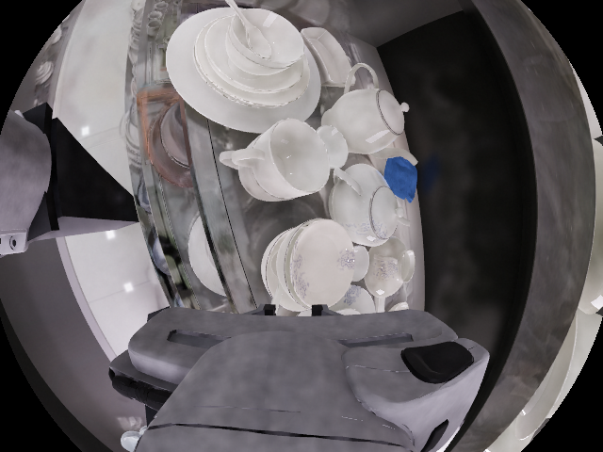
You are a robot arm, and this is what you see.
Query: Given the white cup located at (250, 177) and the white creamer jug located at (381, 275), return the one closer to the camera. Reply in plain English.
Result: Checking the white cup located at (250, 177) against the white creamer jug located at (381, 275), the one with less depth is the white cup.
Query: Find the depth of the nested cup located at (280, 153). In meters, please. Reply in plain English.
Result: Measured from the camera, the nested cup located at (280, 153) is 0.278 m away.
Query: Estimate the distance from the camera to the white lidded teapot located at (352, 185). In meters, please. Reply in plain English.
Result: The z-distance from the camera to the white lidded teapot located at (352, 185) is 0.294 m.
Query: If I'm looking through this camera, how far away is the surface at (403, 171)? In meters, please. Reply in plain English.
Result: Judging by eye, the surface at (403, 171) is 0.517 m from the camera.
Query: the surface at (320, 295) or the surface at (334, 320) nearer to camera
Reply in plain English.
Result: Looking at the surface at (320, 295) and the surface at (334, 320), what sits nearer the lens is the surface at (334, 320).
